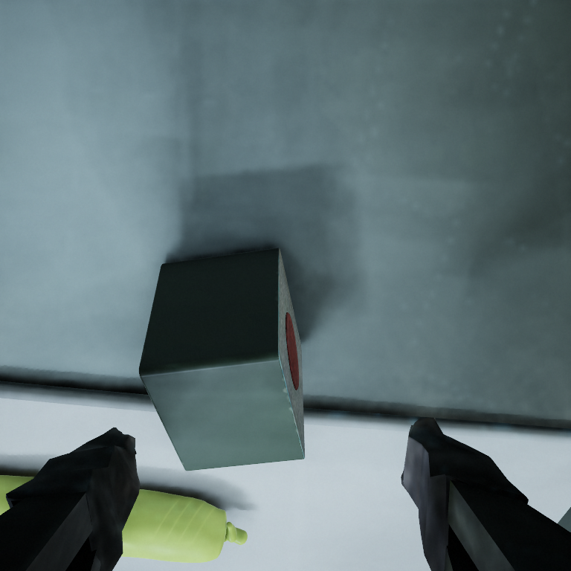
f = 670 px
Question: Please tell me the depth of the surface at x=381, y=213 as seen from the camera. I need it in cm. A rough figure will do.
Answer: ~15 centimeters

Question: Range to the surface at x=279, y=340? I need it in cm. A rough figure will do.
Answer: ~14 centimeters

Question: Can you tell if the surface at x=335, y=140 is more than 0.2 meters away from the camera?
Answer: no

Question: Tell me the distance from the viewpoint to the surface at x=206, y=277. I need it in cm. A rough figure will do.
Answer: ~15 centimeters

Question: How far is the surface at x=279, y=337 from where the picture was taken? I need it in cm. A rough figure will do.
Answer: ~14 centimeters

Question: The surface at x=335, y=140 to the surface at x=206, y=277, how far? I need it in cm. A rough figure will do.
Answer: ~4 centimeters

